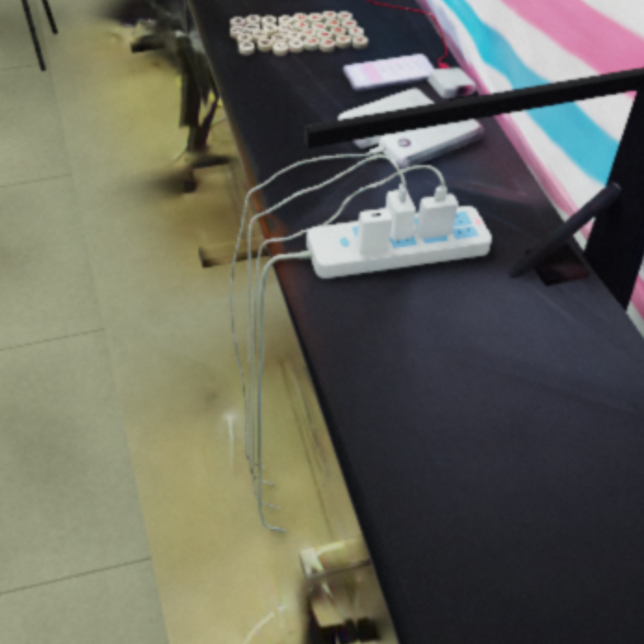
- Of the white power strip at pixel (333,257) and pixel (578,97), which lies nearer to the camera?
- pixel (578,97)
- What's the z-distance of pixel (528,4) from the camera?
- about 119.6 cm
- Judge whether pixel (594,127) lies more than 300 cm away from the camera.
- no
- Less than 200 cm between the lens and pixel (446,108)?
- yes
